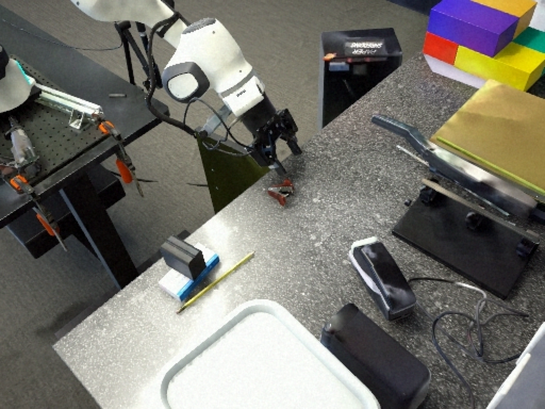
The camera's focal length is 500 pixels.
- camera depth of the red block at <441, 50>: 133 cm
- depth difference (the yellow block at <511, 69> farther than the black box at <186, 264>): 32 cm
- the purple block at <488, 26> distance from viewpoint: 121 cm
